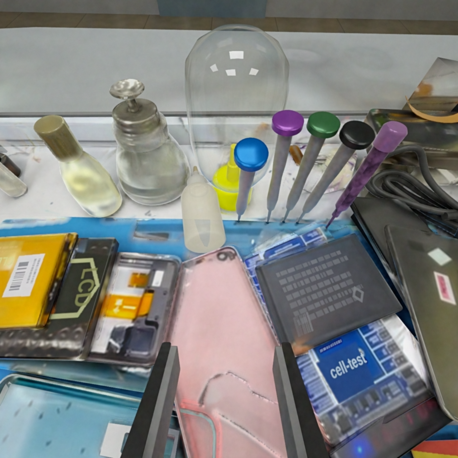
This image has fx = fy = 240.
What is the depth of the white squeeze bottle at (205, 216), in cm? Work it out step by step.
True size: about 3.5 cm
Edges: (182, 221), (221, 213)
Apparent size = sqrt((221 - 182)^2 + (221 - 213)^2) = 40 px
Depth = focal length * true size / apparent size = 240 * 3.5 / 40 = 21.0 cm
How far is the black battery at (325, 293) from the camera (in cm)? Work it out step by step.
True size: about 9.5 cm
Edges: (269, 314), (381, 274)
Apparent size = sqrt((381 - 269)^2 + (314 - 274)^2) = 119 px
Depth = focal length * true size / apparent size = 240 * 9.5 / 119 = 19.2 cm
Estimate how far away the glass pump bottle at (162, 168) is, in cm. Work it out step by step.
True size: about 7.0 cm
Edges: (118, 179), (188, 163)
Apparent size = sqrt((188 - 118)^2 + (179 - 163)^2) = 72 px
Depth = focal length * true size / apparent size = 240 * 7.0 / 72 = 23.3 cm
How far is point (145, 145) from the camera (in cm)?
20.0
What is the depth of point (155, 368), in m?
0.10
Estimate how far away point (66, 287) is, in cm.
17.7
